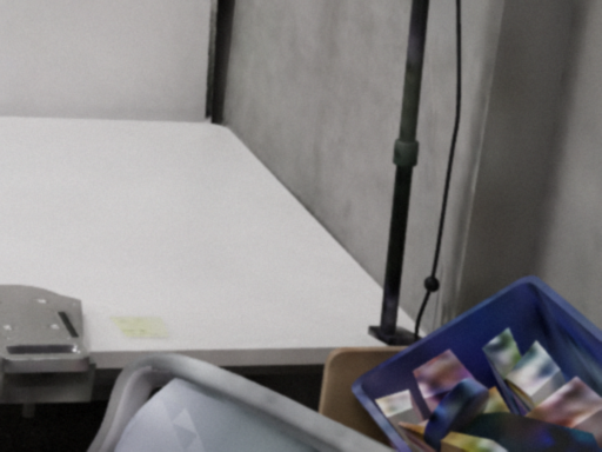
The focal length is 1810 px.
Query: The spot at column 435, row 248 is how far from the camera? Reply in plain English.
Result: It's about 2.77 m away.
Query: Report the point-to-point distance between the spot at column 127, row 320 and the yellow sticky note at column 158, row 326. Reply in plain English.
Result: Roughly 0.05 m.
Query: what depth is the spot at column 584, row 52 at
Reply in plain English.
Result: Maybe 2.55 m.
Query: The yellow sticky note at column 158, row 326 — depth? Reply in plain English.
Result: 2.68 m or so.
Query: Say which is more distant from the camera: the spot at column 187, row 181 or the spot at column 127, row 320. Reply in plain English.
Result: The spot at column 187, row 181 lies farther out.
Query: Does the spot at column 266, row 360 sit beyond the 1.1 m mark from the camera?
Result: Yes.
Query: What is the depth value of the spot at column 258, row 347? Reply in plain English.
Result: Somewhere near 2.66 m.
